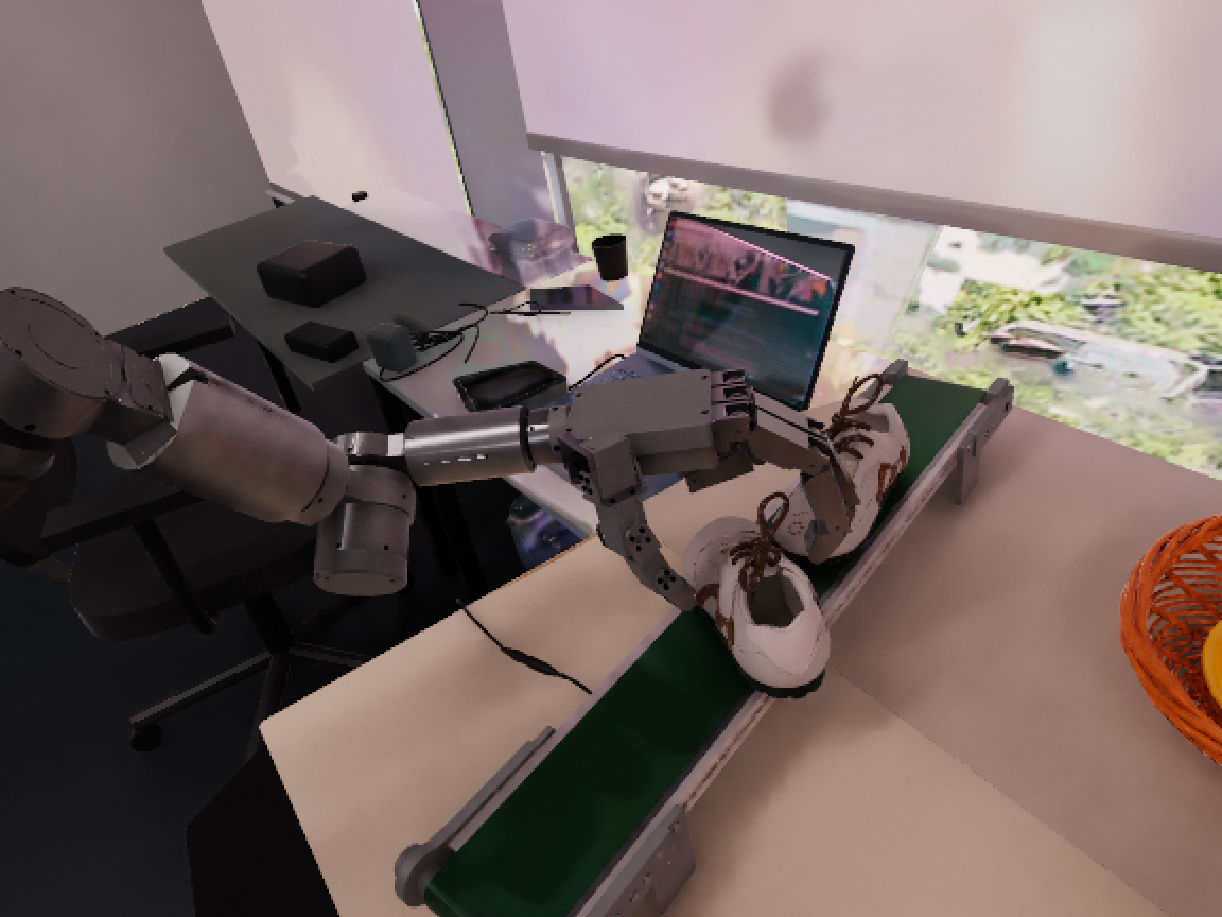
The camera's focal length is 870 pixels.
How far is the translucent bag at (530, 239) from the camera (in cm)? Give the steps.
Real size: about 16.1 cm
Edges: (498, 254), (563, 225)
Size in pixels = sqrt((563 - 498)^2 + (254 - 225)^2) = 71 px
Depth = focal length * real size / size in pixels = 870 * 16.1 / 71 = 197.3 cm
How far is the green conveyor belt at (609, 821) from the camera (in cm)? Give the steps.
Real size: about 13.4 cm
Edges: (535, 738), (676, 896)
Size in pixels = sqrt((676 - 535)^2 + (896 - 738)^2) = 212 px
Depth = focal length * real size / size in pixels = 870 * 13.4 / 212 = 55.0 cm
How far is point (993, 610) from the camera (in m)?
0.708
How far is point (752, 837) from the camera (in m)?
0.588
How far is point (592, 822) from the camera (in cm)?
54.1
